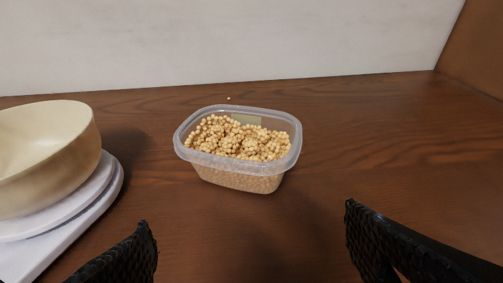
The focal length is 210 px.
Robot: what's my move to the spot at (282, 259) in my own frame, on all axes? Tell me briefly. Move 3.7 centimetres right, 12.3 centimetres down and 8.1 centimetres forward.
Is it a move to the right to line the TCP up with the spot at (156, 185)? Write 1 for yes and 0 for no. 0
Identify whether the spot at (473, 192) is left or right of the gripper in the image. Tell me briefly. It's right for the spot at (473, 192).
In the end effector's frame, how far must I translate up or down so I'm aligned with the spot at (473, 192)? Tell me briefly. You'd move 9.1 centimetres down.
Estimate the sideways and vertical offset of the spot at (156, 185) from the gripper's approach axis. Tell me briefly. Move 12.7 centimetres left and 9.8 centimetres down.
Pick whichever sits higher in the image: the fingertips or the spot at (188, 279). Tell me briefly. In the image, the fingertips appear higher than the spot at (188, 279).
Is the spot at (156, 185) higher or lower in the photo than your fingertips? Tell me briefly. The spot at (156, 185) is higher in the photo.
